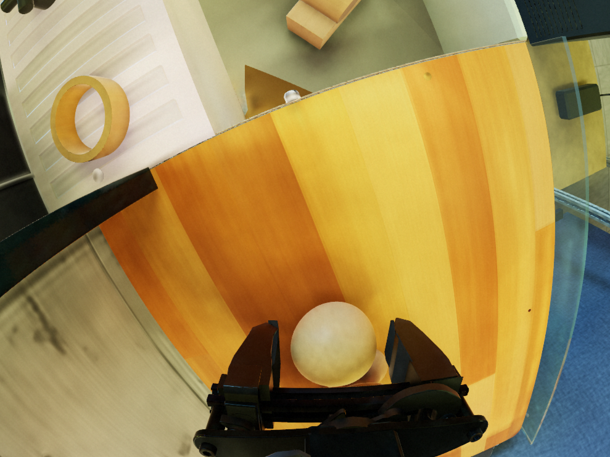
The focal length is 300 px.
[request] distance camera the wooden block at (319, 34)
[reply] 16.1 cm
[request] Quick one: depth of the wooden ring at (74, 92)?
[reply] 10.4 cm
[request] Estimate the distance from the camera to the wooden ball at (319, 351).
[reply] 12.0 cm
